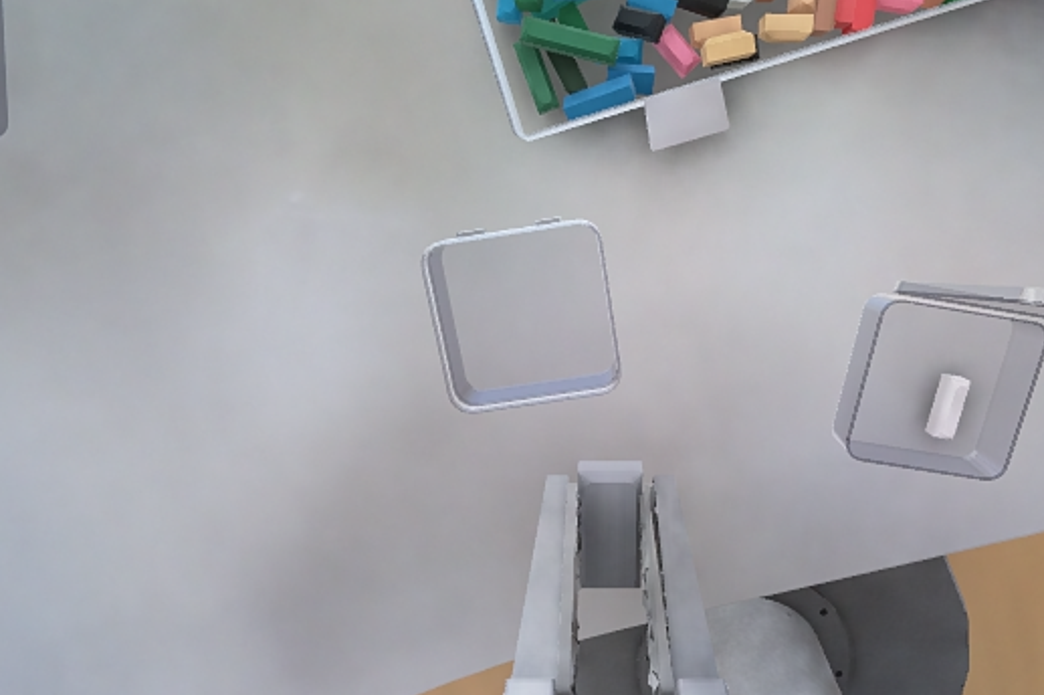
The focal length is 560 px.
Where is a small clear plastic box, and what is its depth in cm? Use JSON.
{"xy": [905, 358], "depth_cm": 19.2}
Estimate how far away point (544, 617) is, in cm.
9.5
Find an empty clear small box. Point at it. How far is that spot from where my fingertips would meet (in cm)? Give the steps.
Where the fingertips would meet: pixel (610, 502), depth ≈ 12.3 cm
Empty clear small box: pixel (552, 342), depth ≈ 17.3 cm
Ahead = object depth - fingertip depth = 17.3 - 12.3 = 5.0 cm
Right of the fingertips ≈ -1.7 cm
Down from the fingertips ≈ -3.1 cm
Straight-line distance = sqrt(ahead^2 + right^2 + down^2) = sqrt(5.0^2 + (-1.7)^2 + (-3.1)^2) = 6.1 cm
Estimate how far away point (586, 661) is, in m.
0.669
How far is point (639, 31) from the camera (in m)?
0.163
